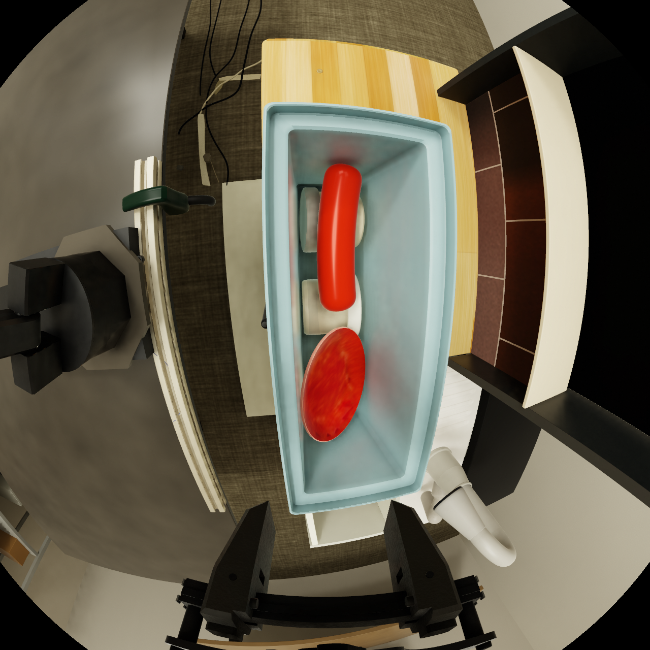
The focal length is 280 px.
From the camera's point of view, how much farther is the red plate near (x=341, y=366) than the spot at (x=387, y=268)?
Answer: around 39 mm
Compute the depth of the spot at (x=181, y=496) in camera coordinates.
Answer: around 357 mm
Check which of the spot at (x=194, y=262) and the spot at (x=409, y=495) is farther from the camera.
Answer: the spot at (x=194, y=262)
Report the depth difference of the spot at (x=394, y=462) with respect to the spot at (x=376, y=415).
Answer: around -36 mm
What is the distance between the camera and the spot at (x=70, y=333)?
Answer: around 164 mm
